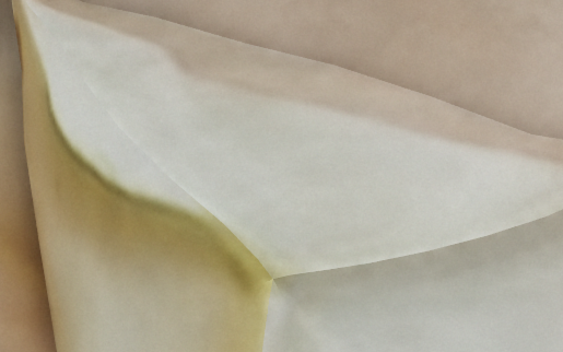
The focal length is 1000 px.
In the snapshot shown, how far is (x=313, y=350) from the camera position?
114 millimetres

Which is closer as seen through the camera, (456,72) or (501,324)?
(501,324)

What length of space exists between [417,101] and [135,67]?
0.041 m

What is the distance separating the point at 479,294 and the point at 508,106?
0.119ft

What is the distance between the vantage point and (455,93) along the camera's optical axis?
0.491ft

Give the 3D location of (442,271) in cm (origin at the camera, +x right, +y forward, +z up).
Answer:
(2.0, 12.2, -1.2)

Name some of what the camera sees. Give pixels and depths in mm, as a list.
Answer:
- triangular dough pastry [204, 311]: 116 mm

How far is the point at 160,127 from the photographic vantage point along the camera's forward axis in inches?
5.00

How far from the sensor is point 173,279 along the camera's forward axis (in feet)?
0.390

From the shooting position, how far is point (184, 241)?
0.387 ft

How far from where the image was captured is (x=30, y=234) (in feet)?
0.473

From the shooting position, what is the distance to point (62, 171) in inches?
5.18

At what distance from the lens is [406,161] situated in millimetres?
135

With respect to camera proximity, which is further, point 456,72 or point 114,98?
point 456,72

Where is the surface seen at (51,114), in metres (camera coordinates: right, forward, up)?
(-0.031, 0.135, 0.008)
